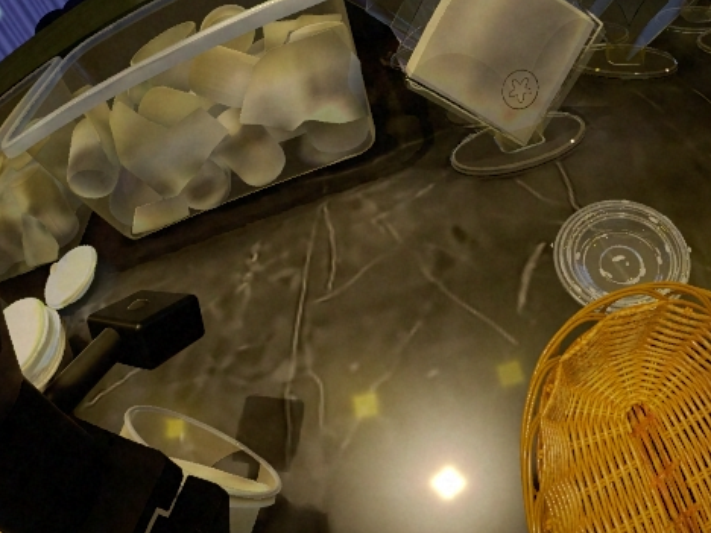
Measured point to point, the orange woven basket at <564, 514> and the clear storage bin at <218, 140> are 35 centimeters apart.
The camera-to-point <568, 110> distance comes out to 36 centimeters.
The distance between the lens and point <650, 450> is 19 centimeters.
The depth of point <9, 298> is 48 centimeters.
